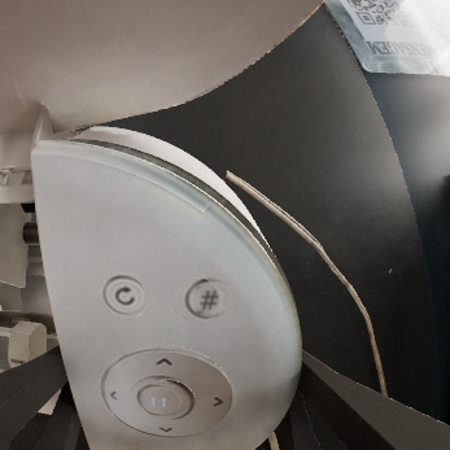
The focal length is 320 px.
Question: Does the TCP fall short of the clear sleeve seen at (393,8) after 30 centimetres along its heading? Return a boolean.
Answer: False

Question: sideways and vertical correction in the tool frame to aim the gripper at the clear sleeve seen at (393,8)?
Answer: 19.9 centimetres to the right and 21.6 centimetres up

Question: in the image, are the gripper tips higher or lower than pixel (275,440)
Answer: Higher

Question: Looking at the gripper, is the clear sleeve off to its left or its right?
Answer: right

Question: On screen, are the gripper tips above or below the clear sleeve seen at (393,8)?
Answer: Below

